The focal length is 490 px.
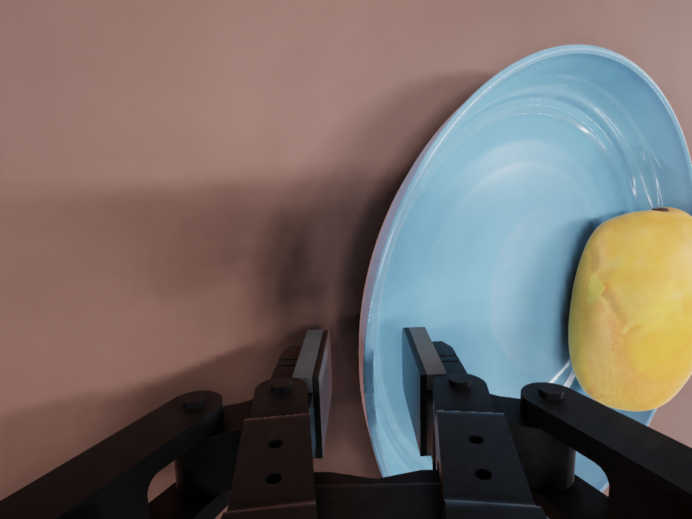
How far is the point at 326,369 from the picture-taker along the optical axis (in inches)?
5.45

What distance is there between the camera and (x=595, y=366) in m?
0.205

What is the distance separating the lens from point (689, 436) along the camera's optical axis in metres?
0.346

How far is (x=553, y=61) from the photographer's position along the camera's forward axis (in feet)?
0.548

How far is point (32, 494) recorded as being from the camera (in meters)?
0.078

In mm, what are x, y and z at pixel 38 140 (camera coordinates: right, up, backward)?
(-72, 28, -114)

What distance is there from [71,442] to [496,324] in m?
0.156

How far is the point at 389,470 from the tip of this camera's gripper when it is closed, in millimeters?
34

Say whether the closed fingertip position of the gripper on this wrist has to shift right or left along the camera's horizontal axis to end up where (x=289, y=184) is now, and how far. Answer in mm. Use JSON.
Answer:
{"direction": "left", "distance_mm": 24}

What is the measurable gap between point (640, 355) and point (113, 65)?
0.685ft

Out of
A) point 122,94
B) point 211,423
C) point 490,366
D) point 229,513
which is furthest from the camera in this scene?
point 490,366

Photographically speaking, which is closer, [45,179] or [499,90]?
[45,179]

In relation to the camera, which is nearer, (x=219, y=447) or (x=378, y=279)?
(x=219, y=447)

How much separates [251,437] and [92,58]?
97mm

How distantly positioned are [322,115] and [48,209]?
8.1cm

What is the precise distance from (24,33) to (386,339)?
0.442ft

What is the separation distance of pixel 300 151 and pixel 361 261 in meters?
0.044

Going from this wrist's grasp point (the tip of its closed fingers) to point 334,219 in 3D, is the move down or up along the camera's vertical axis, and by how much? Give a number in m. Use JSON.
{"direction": "up", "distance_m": 0.046}

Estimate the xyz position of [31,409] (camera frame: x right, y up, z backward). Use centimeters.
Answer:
(-7.9, -3.8, -12.3)

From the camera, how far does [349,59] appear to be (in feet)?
0.505

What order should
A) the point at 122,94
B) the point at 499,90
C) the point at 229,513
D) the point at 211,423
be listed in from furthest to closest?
the point at 499,90, the point at 122,94, the point at 211,423, the point at 229,513

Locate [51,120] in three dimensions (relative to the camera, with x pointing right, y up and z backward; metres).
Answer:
(-0.070, 0.033, -0.115)

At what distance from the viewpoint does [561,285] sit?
223 mm

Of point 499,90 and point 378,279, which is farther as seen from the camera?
point 499,90

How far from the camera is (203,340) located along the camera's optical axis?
14.4 centimetres

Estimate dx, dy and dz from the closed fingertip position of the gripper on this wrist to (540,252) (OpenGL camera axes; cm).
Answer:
(7.8, 3.6, -6.1)

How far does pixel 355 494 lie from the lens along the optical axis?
7.7cm
